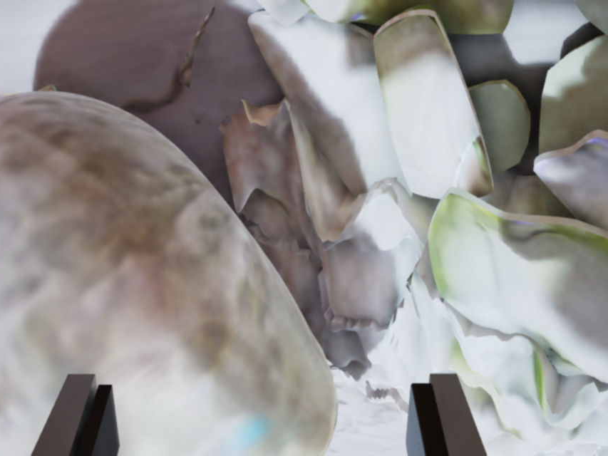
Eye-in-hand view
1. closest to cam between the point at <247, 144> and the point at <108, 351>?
point at <108, 351>
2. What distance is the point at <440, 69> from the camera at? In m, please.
0.172
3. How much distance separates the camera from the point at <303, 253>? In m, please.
0.230
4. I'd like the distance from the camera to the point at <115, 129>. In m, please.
0.181
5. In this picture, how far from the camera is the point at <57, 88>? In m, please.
0.246
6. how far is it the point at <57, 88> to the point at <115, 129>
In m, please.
0.075
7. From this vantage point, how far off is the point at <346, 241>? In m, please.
0.206
